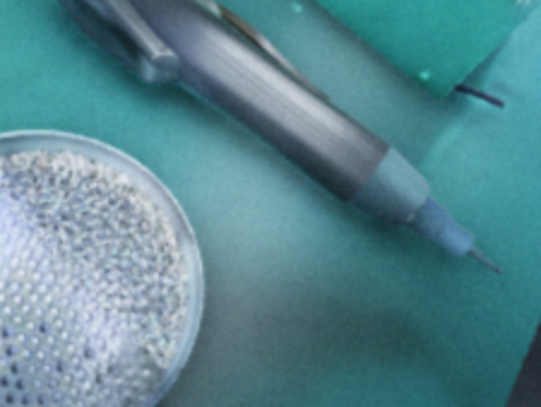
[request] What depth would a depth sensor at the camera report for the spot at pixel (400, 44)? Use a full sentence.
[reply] In this image, the depth of the spot at pixel (400, 44) is roughly 304 mm.
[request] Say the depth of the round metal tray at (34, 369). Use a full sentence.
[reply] The round metal tray at (34, 369) appears at a camera distance of 199 mm.
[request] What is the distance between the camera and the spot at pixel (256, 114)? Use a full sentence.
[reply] The camera sees the spot at pixel (256, 114) at a depth of 253 mm.
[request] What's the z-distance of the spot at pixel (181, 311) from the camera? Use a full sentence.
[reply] By my estimate, the spot at pixel (181, 311) is 222 mm from the camera.
